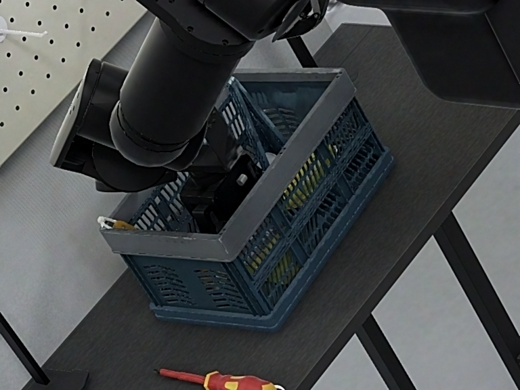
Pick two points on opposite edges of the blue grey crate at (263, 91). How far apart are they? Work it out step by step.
Physical span ≈ 36.5 cm
Edges: (155, 316), (354, 87)
Span in the image = √((354 - 155)² + (316 - 87)²) = 303 px
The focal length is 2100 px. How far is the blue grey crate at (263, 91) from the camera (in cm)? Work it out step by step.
Distance from the camera = focal length · physical span / span in the image = 2100 · 36.5 / 303 = 253.0 cm
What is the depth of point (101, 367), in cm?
253.7
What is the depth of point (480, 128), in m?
2.553
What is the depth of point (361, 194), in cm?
253.1
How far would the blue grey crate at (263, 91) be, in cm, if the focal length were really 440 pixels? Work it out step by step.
Distance from the camera = focal length · physical span / span in the image = 440 · 36.5 / 303 = 53.0 cm
